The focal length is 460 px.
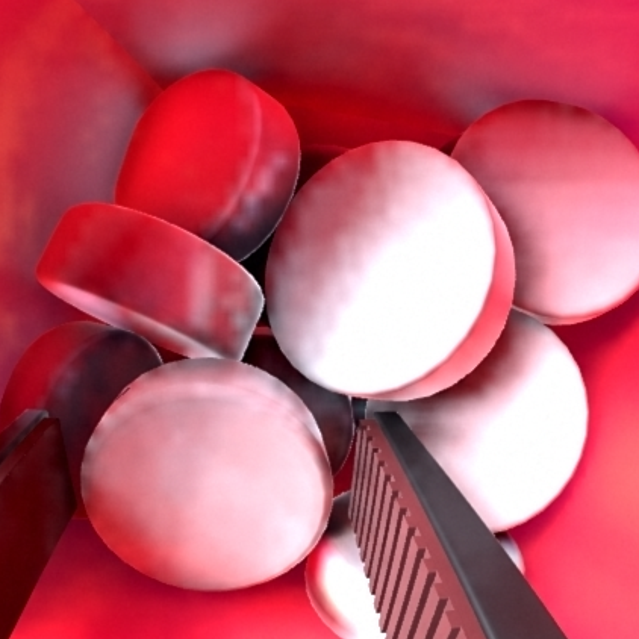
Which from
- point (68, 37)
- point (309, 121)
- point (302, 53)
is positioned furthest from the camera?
point (309, 121)

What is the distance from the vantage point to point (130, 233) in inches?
2.86

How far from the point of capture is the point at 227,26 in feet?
0.253

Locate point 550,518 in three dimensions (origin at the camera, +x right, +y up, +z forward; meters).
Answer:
(0.056, -0.044, 0.092)

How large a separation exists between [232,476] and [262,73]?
92mm

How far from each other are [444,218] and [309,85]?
0.192 ft

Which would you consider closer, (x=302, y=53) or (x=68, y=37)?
(x=68, y=37)

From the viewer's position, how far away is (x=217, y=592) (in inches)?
3.31

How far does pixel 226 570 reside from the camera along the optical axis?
0.081 meters

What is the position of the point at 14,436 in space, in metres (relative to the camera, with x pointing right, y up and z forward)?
(-0.051, -0.019, 0.062)

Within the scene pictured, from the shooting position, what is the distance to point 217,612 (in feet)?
0.256

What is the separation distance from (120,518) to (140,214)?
5.7 cm

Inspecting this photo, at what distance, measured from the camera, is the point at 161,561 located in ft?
0.258

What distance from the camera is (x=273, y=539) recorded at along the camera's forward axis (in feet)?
0.265

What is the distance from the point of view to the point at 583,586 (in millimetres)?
72

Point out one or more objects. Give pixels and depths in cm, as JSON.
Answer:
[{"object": "white disc", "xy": [188, 509], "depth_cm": 7.7}]

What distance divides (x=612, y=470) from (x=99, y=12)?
136mm

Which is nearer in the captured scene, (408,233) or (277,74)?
(408,233)
